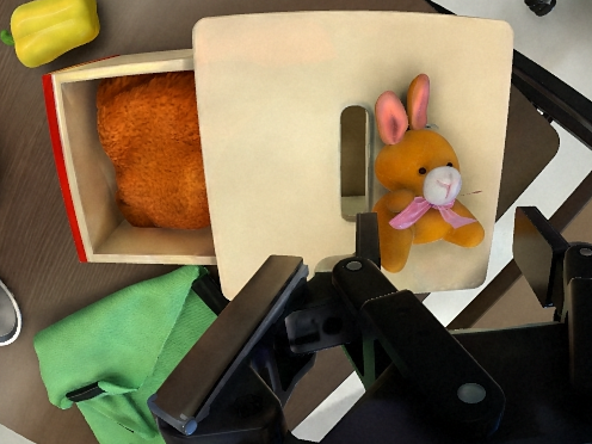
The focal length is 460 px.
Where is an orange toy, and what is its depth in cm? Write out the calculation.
Location: (420, 187)
Opposite edges: (378, 99), (430, 242)
Span in pixels = √((430 - 378)² + (242 - 99)²) = 152 px
Physical span ≈ 6.9 cm
Distance from the camera = focal length × physical span / span in pixels = 460 × 6.9 / 152 = 20.9 cm
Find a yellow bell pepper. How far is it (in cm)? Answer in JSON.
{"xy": [39, 22], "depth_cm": 21.7}
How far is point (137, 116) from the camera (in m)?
0.23
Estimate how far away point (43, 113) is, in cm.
27.9
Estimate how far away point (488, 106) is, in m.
0.21
